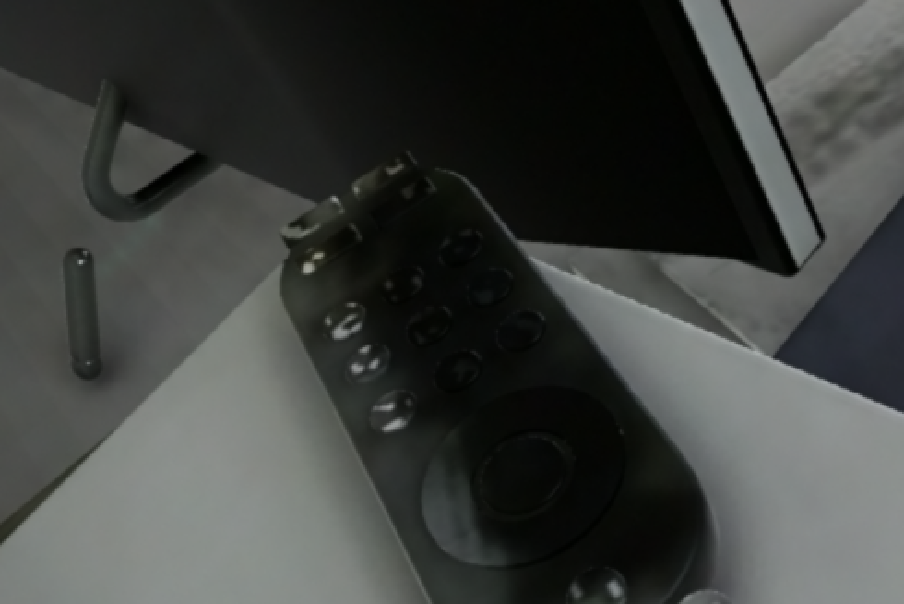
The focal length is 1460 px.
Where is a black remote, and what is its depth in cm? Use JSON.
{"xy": [591, 571], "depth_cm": 17.9}
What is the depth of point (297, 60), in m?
0.370
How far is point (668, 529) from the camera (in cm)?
17.9
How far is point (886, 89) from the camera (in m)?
0.432
